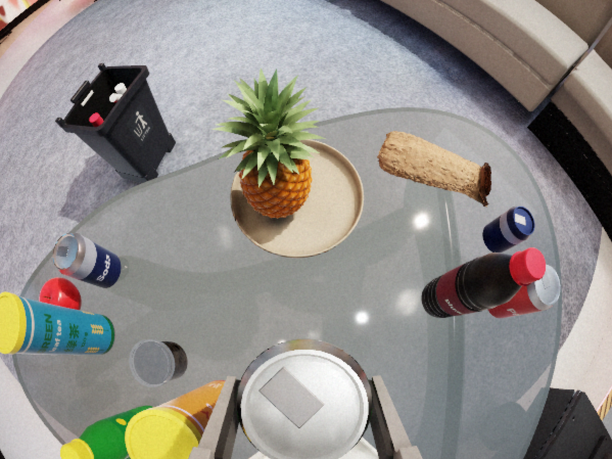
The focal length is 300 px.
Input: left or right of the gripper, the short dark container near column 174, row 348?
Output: The answer is left.
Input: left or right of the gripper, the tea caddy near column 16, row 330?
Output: The answer is left.
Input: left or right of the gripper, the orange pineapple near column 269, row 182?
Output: The answer is left.
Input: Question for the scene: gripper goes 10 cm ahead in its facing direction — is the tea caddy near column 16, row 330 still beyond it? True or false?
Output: false
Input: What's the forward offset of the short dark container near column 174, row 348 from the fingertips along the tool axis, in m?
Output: 0.201 m.
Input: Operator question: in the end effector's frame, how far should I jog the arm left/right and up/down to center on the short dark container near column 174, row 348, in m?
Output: Move the gripper 0.170 m to the left and 0.124 m down.
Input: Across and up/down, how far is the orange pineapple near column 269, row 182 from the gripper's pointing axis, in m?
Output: To line the gripper up with the orange pineapple near column 269, row 182 in its own frame, it should move 0.038 m to the left and 0.082 m up.
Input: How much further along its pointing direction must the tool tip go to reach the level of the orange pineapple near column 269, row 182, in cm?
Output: Still 23.6 cm.
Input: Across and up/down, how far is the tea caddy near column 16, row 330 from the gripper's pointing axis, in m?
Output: In the gripper frame, pointing the fingers straight at the tea caddy near column 16, row 330 calls for a shift of 0.291 m to the left and 0.035 m down.
